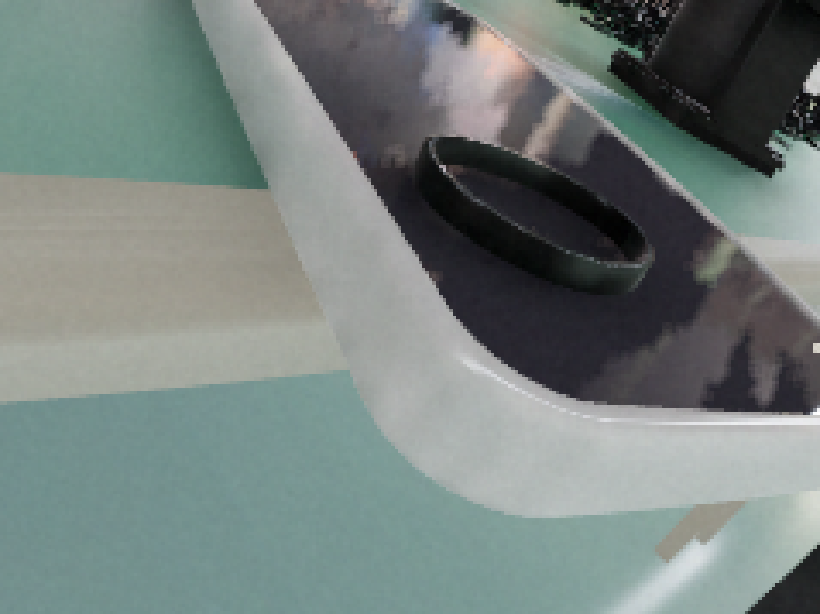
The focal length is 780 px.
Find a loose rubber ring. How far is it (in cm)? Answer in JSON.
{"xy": [437, 183], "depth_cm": 6.9}
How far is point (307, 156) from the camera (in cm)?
7.4
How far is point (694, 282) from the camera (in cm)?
9.1
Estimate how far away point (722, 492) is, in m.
0.067
